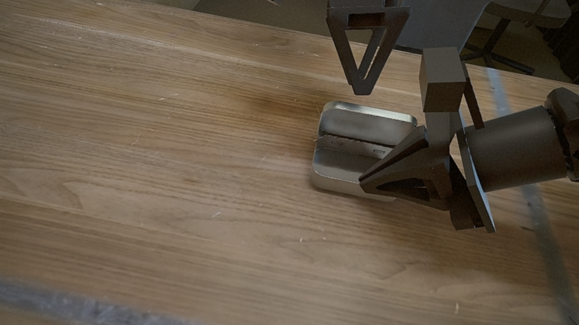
Is the spot at (35, 23) more distant from the camera than 90 centimetres?
[A] Yes
[B] No
B
how much farther is the spot at (338, 165) compared to the spot at (298, 249)
[A] 13.7 centimetres
[B] 57.0 centimetres
[C] 6.7 centimetres
[D] 27.9 centimetres
C
Camera-to-spot at (398, 149) range?
[A] 128.2 centimetres
[B] 61.2 centimetres
[C] 29.2 centimetres
[D] 14.0 centimetres
C
So how far away from us is the spot at (222, 197) in this picture?
[A] 19.2 centimetres
[B] 11.4 centimetres
[C] 32.5 centimetres
[D] 55.0 centimetres
C
Looking at this photo, what's the depth of the spot at (446, 114)?
[A] 28.2 centimetres
[B] 17.3 centimetres
A
